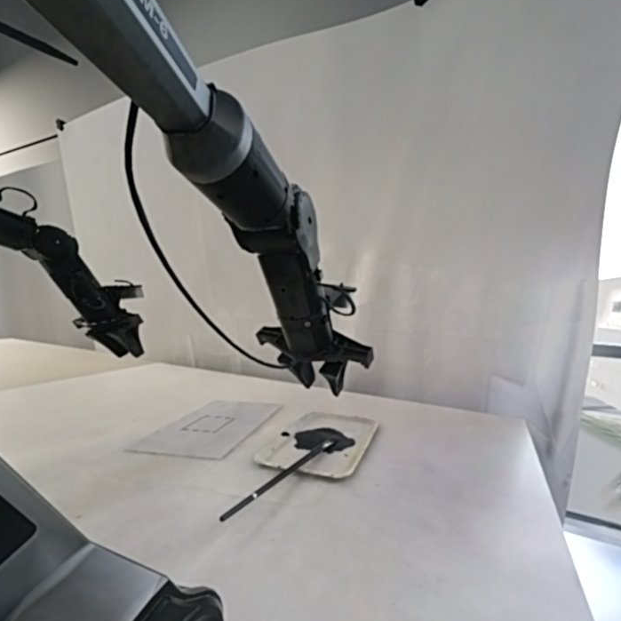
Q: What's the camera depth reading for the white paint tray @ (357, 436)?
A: Roughly 58.6 centimeters.
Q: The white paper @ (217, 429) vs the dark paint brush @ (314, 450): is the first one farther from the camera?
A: Yes.
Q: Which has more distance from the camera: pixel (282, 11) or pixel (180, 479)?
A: Pixel (282, 11).
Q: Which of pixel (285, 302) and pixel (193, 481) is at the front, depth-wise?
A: Pixel (285, 302).
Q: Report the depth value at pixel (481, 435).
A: Roughly 54.6 centimeters.
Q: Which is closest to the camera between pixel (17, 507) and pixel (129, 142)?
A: Pixel (17, 507).
